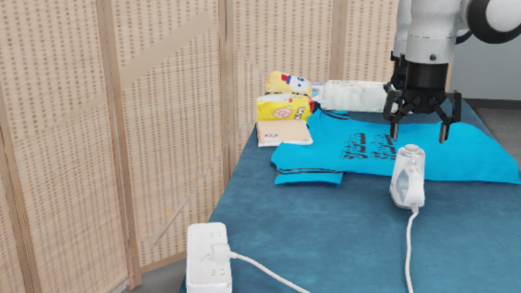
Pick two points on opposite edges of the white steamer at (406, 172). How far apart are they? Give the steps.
Physical size ≈ 12.5 cm
Opposite edges: (406, 208), (407, 150)
Size in pixels = √((407 - 406)² + (208 - 150)²) = 58 px
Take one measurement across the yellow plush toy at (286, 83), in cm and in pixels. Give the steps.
Physical size ≈ 16.0 cm
Opposite edges: (266, 80), (312, 87)
Size in pixels = √((312 - 266)² + (87 - 80)²) = 47 px
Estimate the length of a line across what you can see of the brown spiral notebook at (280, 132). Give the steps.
Physical size ≈ 15.3 cm
Opposite edges: (256, 133), (309, 131)
Size in pixels = √((309 - 256)² + (133 - 131)²) = 53 px
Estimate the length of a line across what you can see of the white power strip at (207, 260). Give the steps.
Physical size ≈ 7.1 cm
Opposite edges: (186, 260), (229, 260)
Size in pixels = 229 - 186 = 43 px
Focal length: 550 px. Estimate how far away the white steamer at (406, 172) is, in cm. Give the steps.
Distance = focal length × physical size / size in pixels = 550 × 12.5 / 58 = 118.5 cm
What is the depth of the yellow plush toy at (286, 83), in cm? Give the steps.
Distance = focal length × physical size / size in pixels = 550 × 16.0 / 47 = 187.2 cm
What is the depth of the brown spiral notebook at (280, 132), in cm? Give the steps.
Distance = focal length × physical size / size in pixels = 550 × 15.3 / 53 = 158.8 cm
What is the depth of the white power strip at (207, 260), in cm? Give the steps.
Distance = focal length × physical size / size in pixels = 550 × 7.1 / 43 = 90.8 cm
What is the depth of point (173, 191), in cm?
228.2
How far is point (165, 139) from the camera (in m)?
2.175
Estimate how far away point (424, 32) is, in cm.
99.1
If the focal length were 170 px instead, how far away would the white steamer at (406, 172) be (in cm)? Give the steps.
Distance = focal length × physical size / size in pixels = 170 × 12.5 / 58 = 36.6 cm
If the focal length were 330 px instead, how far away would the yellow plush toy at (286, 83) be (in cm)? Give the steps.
Distance = focal length × physical size / size in pixels = 330 × 16.0 / 47 = 112.3 cm
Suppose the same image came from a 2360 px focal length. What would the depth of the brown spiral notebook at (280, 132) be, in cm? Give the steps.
Distance = focal length × physical size / size in pixels = 2360 × 15.3 / 53 = 681.3 cm
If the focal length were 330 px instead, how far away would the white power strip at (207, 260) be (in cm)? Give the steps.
Distance = focal length × physical size / size in pixels = 330 × 7.1 / 43 = 54.5 cm
